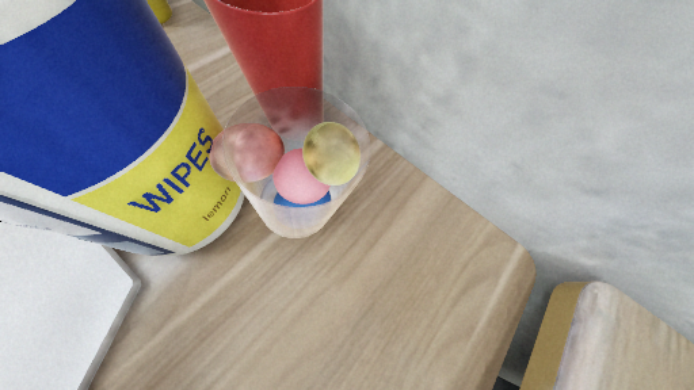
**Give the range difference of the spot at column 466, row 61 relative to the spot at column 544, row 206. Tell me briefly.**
-3.4cm, approximately.

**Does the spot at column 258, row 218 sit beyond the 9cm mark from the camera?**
Yes

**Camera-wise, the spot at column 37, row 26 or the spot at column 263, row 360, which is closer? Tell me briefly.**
The spot at column 37, row 26, it seems.

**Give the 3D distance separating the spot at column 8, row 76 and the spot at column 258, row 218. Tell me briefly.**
15.4cm or so.

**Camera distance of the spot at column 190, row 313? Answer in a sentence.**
It's 16.8cm away.

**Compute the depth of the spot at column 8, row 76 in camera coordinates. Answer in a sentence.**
It's about 6.0cm away.

